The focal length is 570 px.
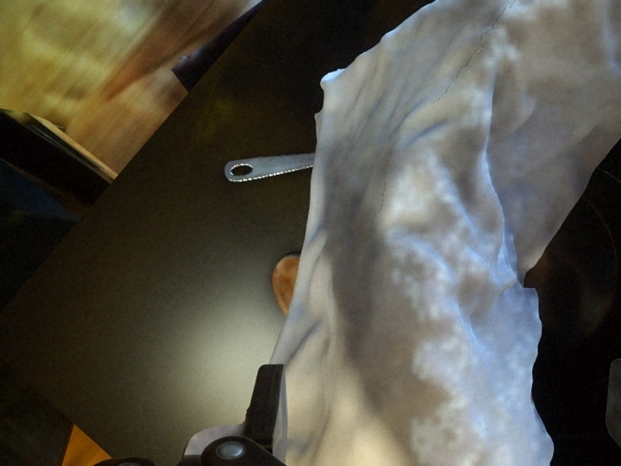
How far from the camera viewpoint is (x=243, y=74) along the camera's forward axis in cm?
48.5

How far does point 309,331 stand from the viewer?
279 mm

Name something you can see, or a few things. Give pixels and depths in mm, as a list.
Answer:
- metal serving utensil (259, 165): 481 mm

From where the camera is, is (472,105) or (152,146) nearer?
(472,105)

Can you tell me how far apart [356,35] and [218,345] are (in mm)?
290

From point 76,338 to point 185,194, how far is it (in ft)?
0.515

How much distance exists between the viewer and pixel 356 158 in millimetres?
243

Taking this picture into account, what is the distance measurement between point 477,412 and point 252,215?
1.028 ft

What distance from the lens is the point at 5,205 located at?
2.639 feet

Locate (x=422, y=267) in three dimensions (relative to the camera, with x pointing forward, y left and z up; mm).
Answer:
(194, -38, -12)

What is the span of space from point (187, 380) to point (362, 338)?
326mm

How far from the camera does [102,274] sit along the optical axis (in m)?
0.491

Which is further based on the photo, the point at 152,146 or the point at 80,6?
the point at 80,6

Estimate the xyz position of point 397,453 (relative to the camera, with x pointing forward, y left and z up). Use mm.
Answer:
(196, -30, -76)

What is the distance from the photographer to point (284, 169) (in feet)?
1.575

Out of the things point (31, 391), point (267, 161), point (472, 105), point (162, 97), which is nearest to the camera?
point (472, 105)

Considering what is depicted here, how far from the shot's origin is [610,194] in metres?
0.446

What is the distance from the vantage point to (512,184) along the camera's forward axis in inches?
10.67
